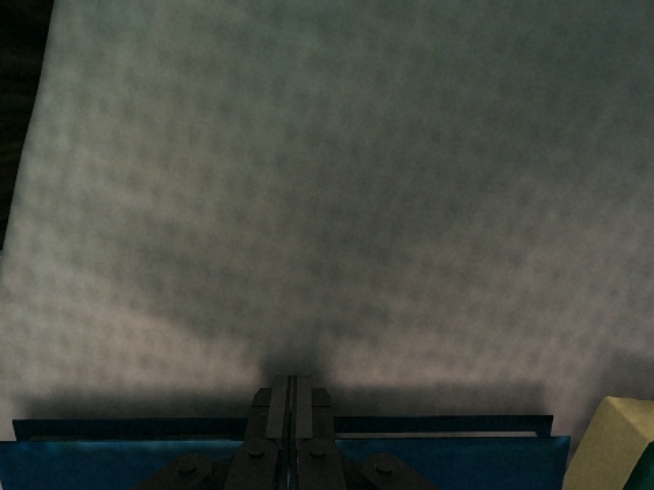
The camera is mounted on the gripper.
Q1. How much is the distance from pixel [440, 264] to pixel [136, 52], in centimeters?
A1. 12.6 cm.

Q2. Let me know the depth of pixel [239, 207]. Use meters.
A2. 0.157 m.

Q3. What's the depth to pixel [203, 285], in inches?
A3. 6.5 in.

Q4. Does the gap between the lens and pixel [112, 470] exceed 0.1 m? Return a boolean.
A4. True

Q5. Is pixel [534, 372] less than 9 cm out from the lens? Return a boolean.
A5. False

